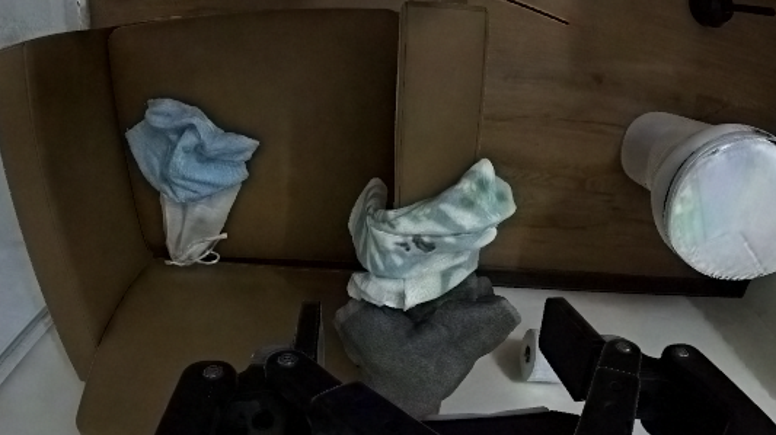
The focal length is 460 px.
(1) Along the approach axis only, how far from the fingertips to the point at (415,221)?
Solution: 408 mm.
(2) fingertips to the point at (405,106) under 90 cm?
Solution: Yes.
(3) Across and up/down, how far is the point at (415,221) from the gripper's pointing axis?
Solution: Right 57 mm, then down 73 mm.
